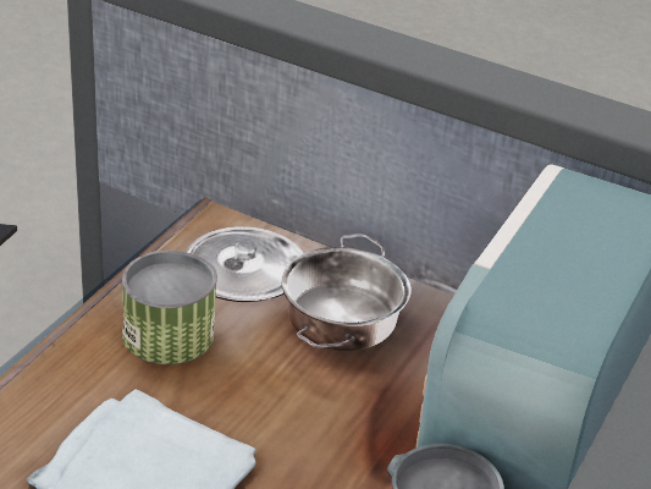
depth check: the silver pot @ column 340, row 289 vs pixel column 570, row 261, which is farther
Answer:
I'd go with the silver pot @ column 340, row 289.
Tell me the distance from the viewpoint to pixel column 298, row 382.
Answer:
It's 89.4 centimeters away.
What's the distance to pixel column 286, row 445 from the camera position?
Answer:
I'd estimate 84.3 centimeters.
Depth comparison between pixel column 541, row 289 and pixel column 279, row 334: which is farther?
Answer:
The farther one is pixel column 279, row 334.
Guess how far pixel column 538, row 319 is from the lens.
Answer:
Maybe 72.2 centimeters.
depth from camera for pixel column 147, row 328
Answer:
About 88.5 centimeters.
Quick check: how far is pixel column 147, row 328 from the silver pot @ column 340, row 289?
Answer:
Roughly 16.5 centimeters in a straight line.
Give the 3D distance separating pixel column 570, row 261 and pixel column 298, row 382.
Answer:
Estimated: 22.3 centimeters.
